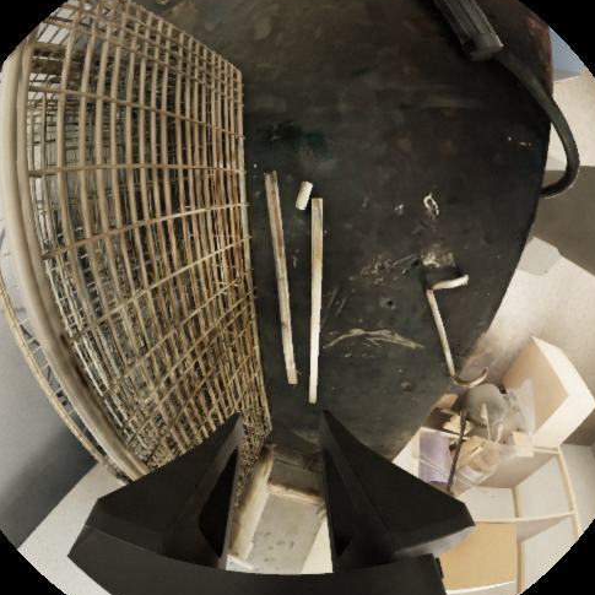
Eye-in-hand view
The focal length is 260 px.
the thin flat bar at (317, 216) camera range (mm) = 157
range to the long thin bar at (279, 259) (mm) = 179
farther item, the wire basket at (57, 339) vs the hooked metal rod at (428, 292) = hooked metal rod
distance the hooked metal rod at (428, 292) to the thin flat bar at (317, 216) (mm) = 87
farther from viewpoint the surface at (331, 33) vs the black cable at (548, 191) = black cable at (548, 191)
point-to-point distance the surface at (529, 400)–the black cable at (548, 191) (mm) = 1503
camera range to the surface at (160, 299) (mm) = 102
lens-to-surface at (522, 222) distance (mm) = 117
